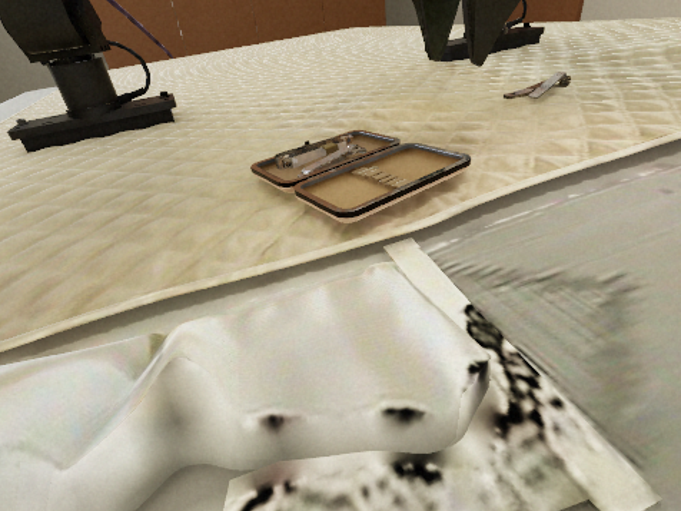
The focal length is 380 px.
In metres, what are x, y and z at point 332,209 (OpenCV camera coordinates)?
(-0.005, -0.024, 0.205)

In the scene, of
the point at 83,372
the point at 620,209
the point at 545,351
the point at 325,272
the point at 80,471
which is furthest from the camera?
the point at 620,209

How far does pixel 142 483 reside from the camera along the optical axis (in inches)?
4.13

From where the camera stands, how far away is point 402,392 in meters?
0.12

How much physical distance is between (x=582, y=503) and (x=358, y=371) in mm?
68

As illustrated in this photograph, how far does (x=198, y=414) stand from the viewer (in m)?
0.11

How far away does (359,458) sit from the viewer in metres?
0.11

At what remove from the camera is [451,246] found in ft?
0.66

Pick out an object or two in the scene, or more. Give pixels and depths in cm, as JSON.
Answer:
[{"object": "large silver nail clipper", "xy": [560, 75], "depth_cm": 39.8}, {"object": "manicure case", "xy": [385, 156], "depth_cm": 27.4}]

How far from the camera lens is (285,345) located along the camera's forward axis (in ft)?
0.48

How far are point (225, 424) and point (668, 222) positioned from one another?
22.8 centimetres

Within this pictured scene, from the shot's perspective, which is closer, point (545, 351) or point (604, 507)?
point (604, 507)

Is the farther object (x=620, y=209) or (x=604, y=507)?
(x=620, y=209)

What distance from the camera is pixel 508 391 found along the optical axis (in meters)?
0.12

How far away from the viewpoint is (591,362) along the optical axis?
0.13 metres

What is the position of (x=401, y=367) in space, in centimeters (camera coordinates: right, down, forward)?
(2.1, 3.9, 13.1)

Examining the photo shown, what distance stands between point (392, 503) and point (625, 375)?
8.8 centimetres

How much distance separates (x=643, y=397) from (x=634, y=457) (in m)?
0.02
